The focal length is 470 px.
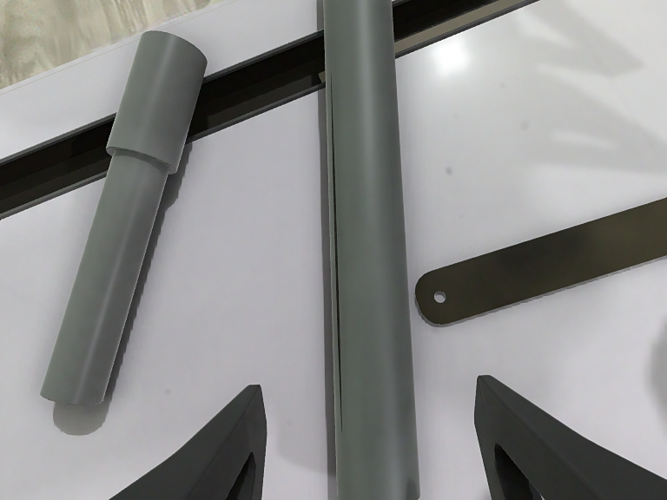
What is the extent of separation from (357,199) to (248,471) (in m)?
0.094

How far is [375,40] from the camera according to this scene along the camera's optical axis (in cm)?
17.4

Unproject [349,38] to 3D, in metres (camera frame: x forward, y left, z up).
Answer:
(0.174, -0.006, 0.078)

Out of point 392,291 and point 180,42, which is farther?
point 180,42

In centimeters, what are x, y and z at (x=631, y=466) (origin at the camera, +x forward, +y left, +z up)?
(6.5, -4.1, -3.0)

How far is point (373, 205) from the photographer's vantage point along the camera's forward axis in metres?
0.162

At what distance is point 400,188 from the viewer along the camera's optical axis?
17.0 cm

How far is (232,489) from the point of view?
0.096 meters

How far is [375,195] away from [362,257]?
0.022 meters

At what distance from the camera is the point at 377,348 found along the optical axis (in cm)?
15.2

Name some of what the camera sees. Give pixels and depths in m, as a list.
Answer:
- short gray pipe (156, 125): 0.175 m
- dark flat blade (469, 289): 0.180 m

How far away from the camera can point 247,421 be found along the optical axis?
0.093m

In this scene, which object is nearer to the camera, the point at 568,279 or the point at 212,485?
the point at 212,485

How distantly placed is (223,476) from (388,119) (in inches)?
5.16

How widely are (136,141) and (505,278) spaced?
14.6 cm

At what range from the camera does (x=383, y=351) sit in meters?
0.152

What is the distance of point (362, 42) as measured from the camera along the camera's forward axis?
0.173 m

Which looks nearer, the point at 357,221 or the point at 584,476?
the point at 584,476
